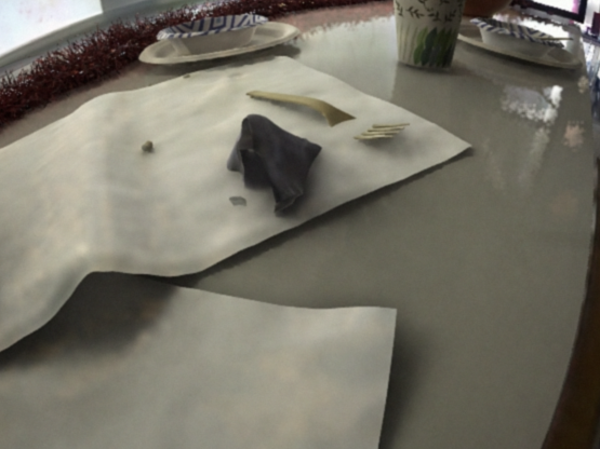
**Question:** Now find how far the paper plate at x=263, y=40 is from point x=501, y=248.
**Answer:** Best guess: 445 mm.

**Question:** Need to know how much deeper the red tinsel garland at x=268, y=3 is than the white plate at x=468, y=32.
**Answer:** It's 123 mm deeper.

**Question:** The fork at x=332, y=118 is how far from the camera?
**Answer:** Around 231 mm.

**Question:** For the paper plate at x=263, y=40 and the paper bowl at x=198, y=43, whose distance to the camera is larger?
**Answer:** I think the paper plate.

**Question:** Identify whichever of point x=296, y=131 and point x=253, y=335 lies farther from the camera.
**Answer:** My answer is point x=296, y=131.

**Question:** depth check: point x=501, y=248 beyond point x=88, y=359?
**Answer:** yes

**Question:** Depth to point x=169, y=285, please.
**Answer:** Close to 136 mm.

